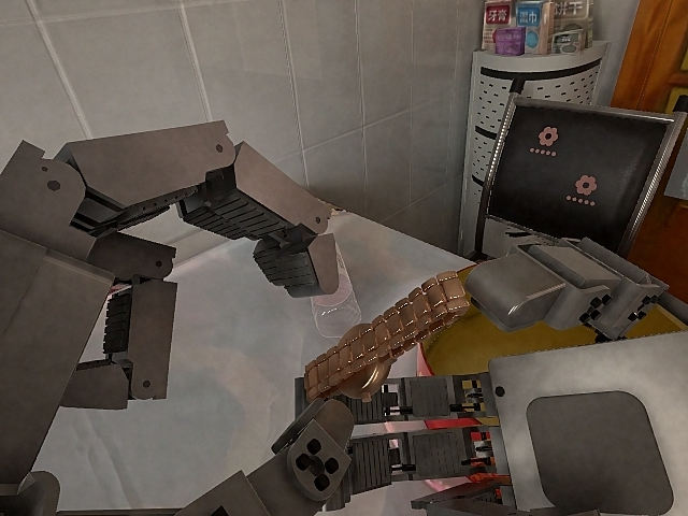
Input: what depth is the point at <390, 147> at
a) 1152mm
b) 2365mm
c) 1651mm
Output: a
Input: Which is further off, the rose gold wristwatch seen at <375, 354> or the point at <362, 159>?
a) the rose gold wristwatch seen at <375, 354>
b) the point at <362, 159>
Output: b
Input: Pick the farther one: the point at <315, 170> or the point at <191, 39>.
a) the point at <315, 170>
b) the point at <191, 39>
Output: a
